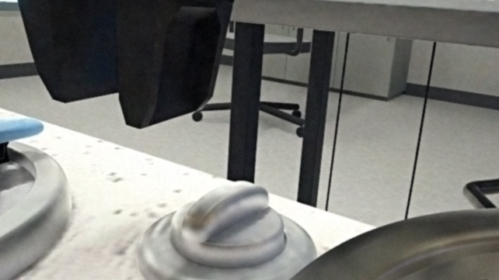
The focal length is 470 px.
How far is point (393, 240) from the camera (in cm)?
5.9
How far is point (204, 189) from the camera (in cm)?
19.1
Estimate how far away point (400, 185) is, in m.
1.861
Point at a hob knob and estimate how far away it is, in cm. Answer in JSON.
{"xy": [249, 238], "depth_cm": 13.2}
